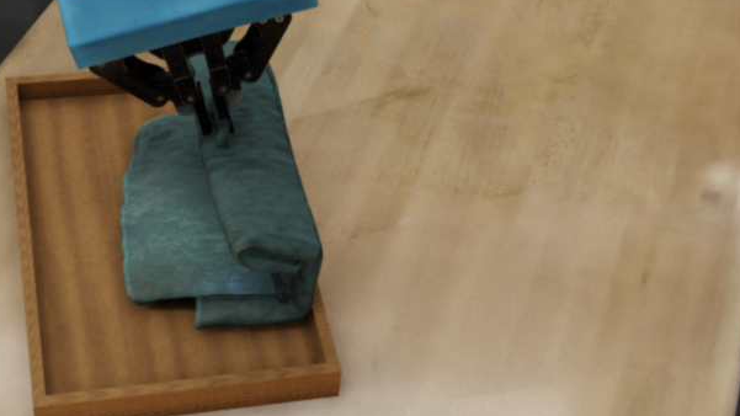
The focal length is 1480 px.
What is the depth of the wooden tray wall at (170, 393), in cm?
90.7
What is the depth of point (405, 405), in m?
0.943
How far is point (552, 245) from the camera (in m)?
1.059
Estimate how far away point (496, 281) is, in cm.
102.9
